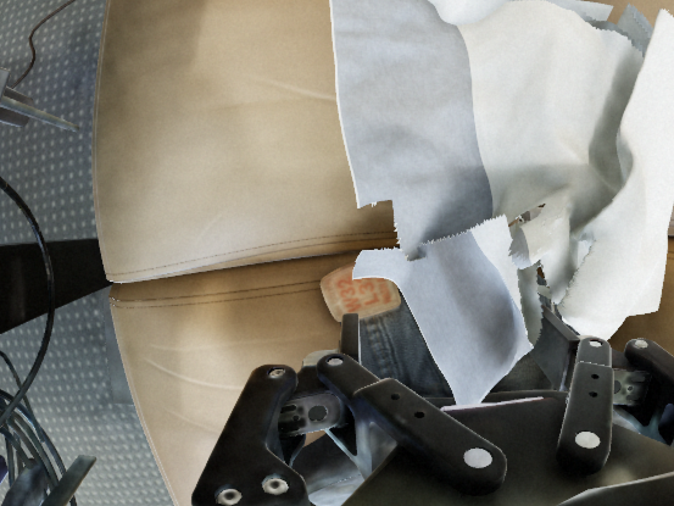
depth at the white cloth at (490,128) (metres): 0.195
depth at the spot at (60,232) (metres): 0.700
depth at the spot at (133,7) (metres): 0.307
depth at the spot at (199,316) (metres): 0.339
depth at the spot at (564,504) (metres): 0.034
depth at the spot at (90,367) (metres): 0.729
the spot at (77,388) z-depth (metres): 0.722
